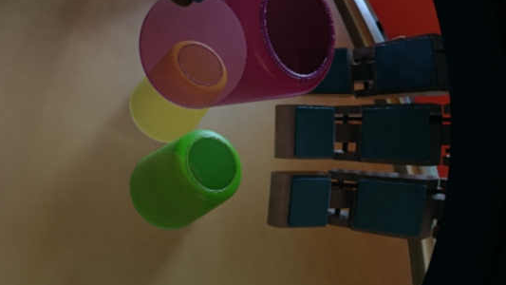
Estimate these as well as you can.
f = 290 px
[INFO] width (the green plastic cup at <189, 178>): 0.06 metres.
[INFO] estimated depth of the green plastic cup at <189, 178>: 0.19 metres.
